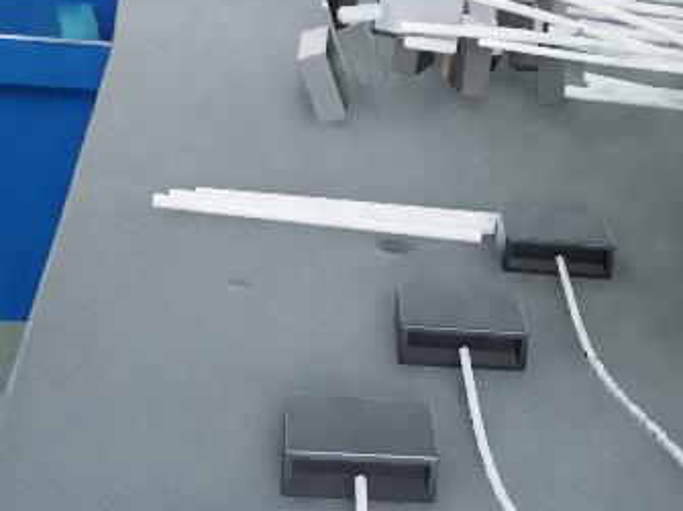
is the white wire at pixel (628, 406) more distant from the lens than the dark grey connector at pixel (541, 235)
Write 1 for yes and 0 for no. 0
Is the spot at (208, 70) or the spot at (573, 190) the nearer one? Answer in a sentence. Depth-wise, of the spot at (208, 70) and the spot at (573, 190), the nearer is the spot at (573, 190).
How far is the spot at (166, 196) to the white wire at pixel (628, 406), in meters? Answer in a sentence. The spot at (166, 196) and the white wire at pixel (628, 406) sit about 0.158 meters from each other.
What's the spatial distance between the spot at (578, 338) and the dark grey connector at pixel (541, 235), in meters? Answer in a sentence. The direct distance between the spot at (578, 338) and the dark grey connector at pixel (541, 235) works out to 0.045 meters.
